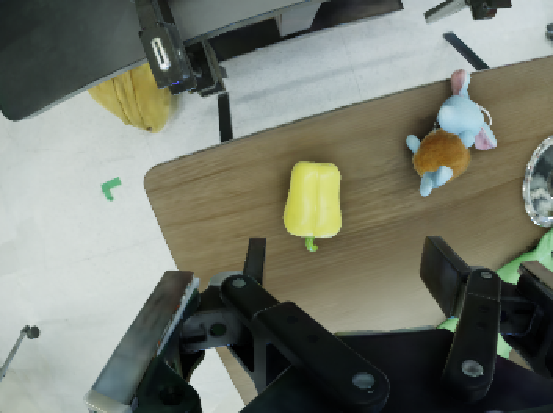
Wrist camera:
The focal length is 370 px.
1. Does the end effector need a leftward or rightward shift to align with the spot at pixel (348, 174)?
right
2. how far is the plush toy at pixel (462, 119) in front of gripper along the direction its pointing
103 millimeters
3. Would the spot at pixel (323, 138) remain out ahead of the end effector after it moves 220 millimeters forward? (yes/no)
no
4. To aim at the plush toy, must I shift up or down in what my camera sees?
up
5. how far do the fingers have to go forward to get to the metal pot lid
136 millimeters
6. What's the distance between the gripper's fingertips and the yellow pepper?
103 millimeters
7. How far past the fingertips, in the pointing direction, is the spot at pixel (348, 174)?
141 millimeters
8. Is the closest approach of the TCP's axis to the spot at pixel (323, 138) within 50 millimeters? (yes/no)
yes
